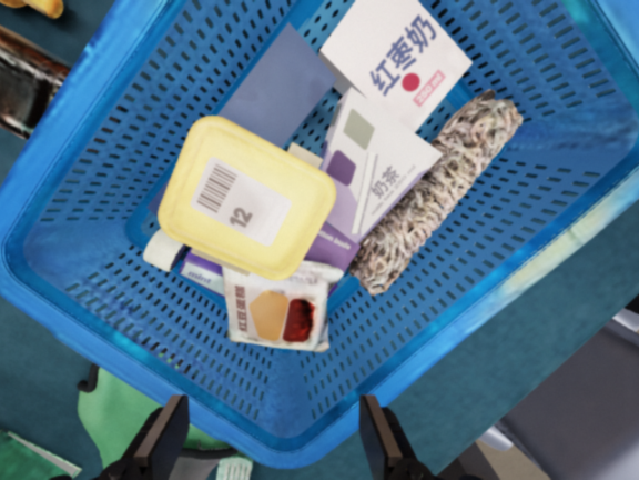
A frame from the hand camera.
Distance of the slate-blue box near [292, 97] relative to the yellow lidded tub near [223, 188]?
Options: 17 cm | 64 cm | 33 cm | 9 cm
9 cm
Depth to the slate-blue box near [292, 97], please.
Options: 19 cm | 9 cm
19 cm
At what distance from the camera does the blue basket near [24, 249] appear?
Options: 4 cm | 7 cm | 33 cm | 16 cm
16 cm
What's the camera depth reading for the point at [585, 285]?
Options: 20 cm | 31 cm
31 cm
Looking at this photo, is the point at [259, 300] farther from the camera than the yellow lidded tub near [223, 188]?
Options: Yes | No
Yes
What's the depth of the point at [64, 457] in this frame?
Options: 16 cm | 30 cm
30 cm
